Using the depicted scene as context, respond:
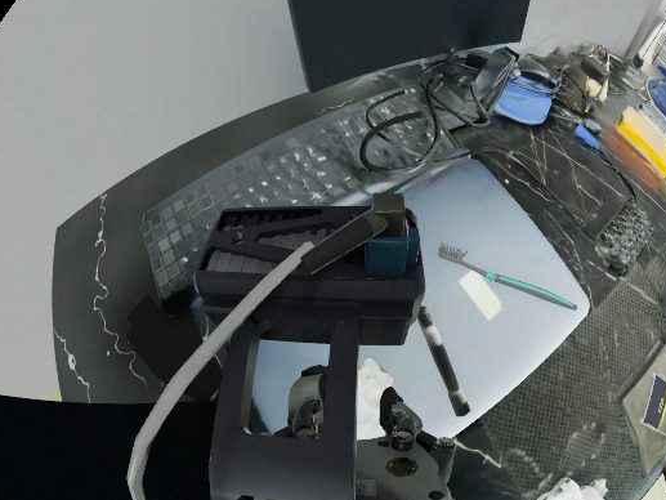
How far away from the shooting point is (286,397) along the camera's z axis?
0.855 feet

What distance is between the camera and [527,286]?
0.27 m

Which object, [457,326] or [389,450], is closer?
[389,450]

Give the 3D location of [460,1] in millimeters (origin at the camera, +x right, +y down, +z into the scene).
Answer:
(176, -375, 311)

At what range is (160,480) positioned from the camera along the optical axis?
0.15m

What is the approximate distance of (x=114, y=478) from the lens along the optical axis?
11.6cm

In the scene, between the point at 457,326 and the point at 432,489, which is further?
the point at 457,326

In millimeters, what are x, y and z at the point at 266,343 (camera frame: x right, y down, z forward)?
(-67, 91, 282)

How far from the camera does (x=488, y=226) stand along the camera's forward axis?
309 mm

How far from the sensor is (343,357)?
6.6 centimetres

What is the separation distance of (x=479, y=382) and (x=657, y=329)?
33.4 centimetres

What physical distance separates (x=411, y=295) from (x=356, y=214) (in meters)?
0.03

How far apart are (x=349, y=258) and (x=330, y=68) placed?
1.161 feet

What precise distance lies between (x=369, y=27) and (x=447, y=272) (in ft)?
1.05

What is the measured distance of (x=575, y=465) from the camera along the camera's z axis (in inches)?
7.91

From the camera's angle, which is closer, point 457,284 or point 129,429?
point 129,429

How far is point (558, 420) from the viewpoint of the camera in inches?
9.09
